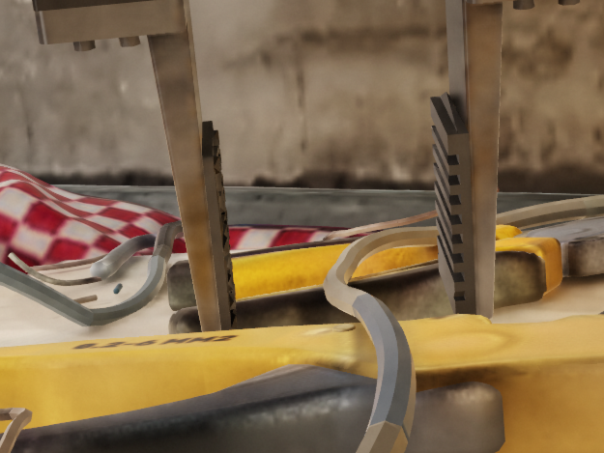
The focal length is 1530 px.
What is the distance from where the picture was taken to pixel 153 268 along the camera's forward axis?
444mm

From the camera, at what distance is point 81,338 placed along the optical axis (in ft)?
1.235

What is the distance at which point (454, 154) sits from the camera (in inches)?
11.20

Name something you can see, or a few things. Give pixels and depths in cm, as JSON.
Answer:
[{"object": "blue-grey cable", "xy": [139, 300], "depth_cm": 40.8}]

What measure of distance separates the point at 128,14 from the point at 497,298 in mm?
124

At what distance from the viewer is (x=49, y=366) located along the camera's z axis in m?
0.273

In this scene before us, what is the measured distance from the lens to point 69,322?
15.82 inches

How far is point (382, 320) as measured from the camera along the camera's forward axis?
23.2 cm

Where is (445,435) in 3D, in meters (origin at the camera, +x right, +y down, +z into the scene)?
(0.021, 0.030, 0.223)

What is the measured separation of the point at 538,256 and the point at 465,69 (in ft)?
0.271

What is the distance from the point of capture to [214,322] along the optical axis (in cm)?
29.5

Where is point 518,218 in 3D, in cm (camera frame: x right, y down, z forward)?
(5.6, -0.2, 39.3)

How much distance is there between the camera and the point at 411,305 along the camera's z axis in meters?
0.336

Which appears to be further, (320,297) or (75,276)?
(75,276)

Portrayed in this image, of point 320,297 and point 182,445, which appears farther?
point 320,297

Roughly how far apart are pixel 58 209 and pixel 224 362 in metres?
0.303

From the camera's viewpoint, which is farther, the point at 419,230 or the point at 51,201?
the point at 51,201
